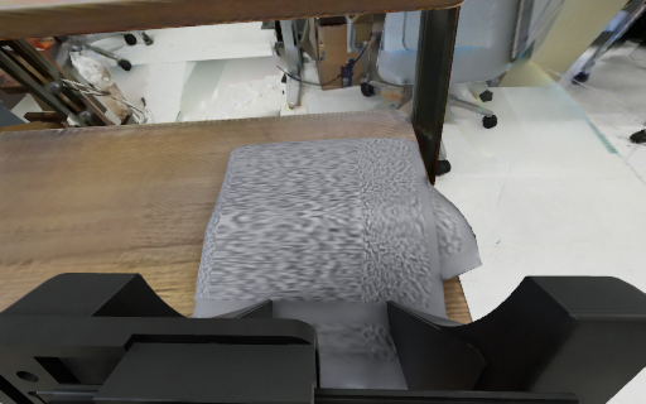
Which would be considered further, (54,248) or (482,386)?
(54,248)

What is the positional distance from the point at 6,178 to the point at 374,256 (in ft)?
1.238

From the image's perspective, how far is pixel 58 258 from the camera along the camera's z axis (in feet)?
0.646

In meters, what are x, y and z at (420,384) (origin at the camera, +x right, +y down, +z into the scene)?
(0.042, 0.078, 0.101)

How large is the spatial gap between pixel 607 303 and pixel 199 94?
5.780ft

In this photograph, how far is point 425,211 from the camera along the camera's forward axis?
17.2 centimetres

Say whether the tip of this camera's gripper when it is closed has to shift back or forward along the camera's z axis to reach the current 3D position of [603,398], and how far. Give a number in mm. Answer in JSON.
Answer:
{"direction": "back", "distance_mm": 102}

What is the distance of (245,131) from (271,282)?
0.578 ft

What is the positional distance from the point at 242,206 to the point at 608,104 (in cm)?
195.9

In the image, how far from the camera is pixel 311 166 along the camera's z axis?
0.205 meters

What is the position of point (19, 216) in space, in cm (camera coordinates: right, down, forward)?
(-28.4, 1.4, 22.0)

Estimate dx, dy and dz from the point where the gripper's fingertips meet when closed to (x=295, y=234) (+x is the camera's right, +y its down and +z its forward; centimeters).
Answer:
(-2.4, -4.4, 1.4)

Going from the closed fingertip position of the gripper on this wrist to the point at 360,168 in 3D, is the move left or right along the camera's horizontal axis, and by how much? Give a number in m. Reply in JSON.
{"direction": "right", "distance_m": 0.028}

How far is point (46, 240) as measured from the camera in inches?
8.10

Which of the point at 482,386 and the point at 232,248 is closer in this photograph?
the point at 482,386

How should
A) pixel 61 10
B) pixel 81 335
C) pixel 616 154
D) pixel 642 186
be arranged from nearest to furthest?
pixel 81 335, pixel 61 10, pixel 642 186, pixel 616 154

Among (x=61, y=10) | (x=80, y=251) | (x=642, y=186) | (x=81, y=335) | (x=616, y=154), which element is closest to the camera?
(x=81, y=335)

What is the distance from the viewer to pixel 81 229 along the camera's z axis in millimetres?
210

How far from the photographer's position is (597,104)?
48.88 inches

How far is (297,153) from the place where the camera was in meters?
0.214

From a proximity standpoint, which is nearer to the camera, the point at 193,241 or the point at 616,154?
the point at 193,241

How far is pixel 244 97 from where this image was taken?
1.410m

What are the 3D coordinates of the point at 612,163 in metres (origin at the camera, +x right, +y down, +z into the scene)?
(1.297, -0.172, 1.052)

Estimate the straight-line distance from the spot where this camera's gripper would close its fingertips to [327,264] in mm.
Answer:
26

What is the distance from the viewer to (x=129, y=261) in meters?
0.192

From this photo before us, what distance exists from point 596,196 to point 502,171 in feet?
1.160
